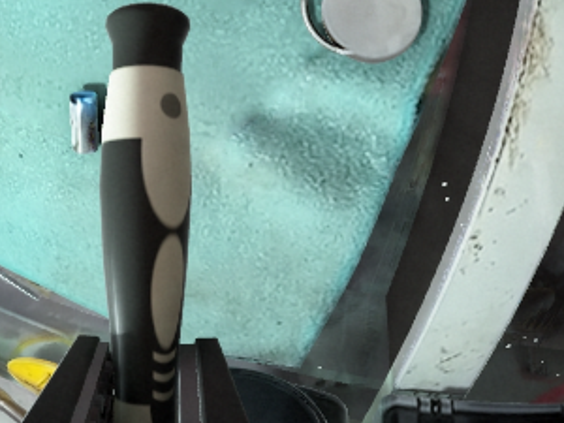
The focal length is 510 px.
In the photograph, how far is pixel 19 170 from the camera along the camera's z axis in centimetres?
23.4

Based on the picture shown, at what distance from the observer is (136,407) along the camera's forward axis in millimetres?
84

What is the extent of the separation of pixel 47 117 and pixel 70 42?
0.130ft

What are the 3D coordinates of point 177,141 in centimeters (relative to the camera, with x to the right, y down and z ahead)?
(-1.8, -1.2, 8.6)

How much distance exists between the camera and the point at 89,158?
226mm

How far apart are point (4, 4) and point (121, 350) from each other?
190mm

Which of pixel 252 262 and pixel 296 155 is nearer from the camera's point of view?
pixel 296 155

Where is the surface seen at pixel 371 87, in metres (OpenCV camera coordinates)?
(0.036, -0.048, 0.197)

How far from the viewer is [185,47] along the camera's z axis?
0.20 meters

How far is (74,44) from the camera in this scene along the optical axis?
201 mm

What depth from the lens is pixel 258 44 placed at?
194 millimetres

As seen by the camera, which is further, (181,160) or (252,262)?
(252,262)

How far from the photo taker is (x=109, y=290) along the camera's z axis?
0.09 meters

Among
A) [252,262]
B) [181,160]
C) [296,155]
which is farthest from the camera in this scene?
[252,262]

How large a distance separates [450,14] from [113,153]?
15.1cm

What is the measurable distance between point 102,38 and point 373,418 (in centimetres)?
24.7

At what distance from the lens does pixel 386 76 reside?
0.638 ft
